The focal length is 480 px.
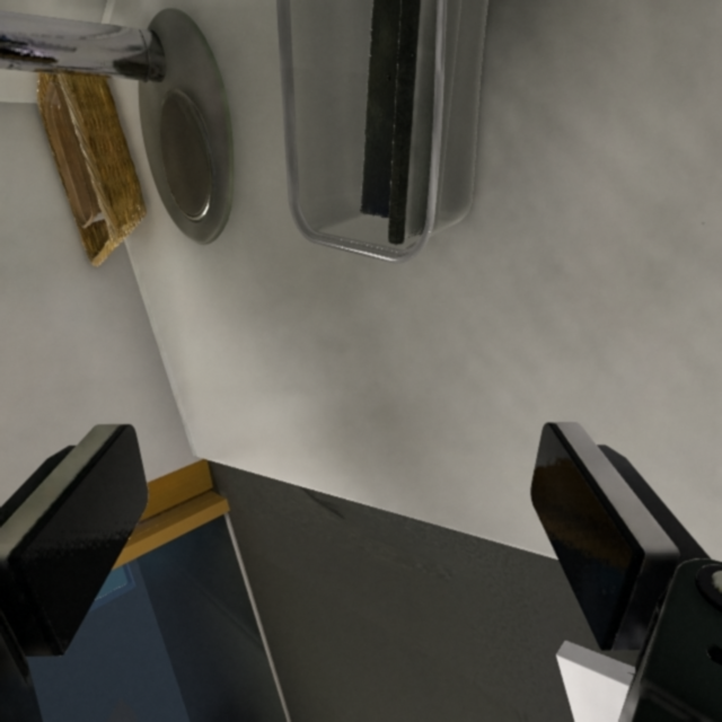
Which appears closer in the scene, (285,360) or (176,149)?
(285,360)

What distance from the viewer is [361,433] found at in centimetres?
40.4

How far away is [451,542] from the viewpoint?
5.827ft

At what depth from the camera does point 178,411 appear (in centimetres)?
78.3

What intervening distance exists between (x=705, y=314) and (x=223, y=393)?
535mm

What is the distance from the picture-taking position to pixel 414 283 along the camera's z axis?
12.18 inches

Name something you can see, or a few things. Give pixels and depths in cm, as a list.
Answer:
- brown wicker basket (120, 204): 60.7 cm
- round grey plate (175, 132): 49.4 cm

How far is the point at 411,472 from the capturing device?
0.367m

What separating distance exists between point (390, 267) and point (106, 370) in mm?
574

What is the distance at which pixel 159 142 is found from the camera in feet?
1.762

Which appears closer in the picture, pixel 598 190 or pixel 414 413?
pixel 598 190

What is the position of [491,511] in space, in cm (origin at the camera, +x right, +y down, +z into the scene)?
(8.5, 9.9, 31.4)

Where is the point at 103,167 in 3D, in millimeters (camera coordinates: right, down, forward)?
(-318, -239, 593)

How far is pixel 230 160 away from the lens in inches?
17.07

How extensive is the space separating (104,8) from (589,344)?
65.0cm

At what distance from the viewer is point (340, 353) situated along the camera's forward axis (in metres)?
0.395

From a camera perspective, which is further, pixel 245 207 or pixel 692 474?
pixel 245 207

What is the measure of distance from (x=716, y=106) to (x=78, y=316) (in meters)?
0.762
